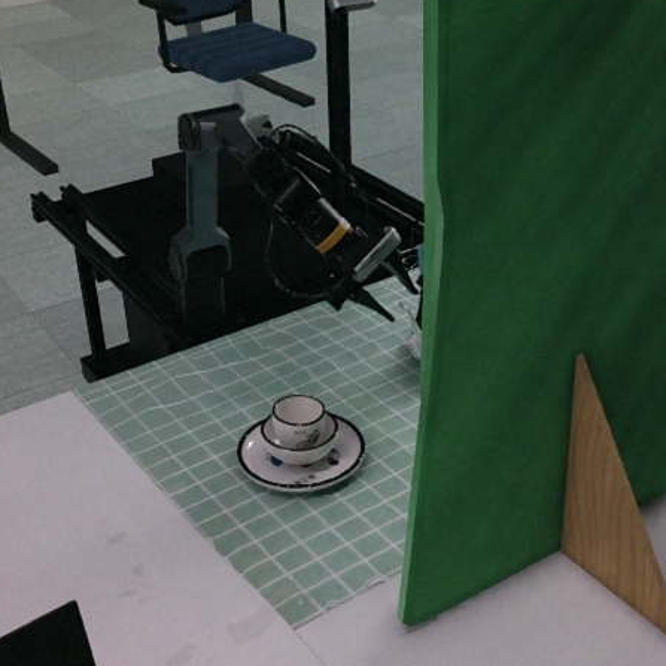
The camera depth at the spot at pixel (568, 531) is 4.6 ft.
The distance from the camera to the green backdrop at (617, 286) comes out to 4.1 ft.
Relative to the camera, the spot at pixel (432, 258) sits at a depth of 3.7 ft.
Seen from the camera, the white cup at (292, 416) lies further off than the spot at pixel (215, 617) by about 0.8 ft.
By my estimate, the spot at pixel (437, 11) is 3.1 ft from the camera.
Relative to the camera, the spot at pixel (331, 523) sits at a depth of 4.9 ft.
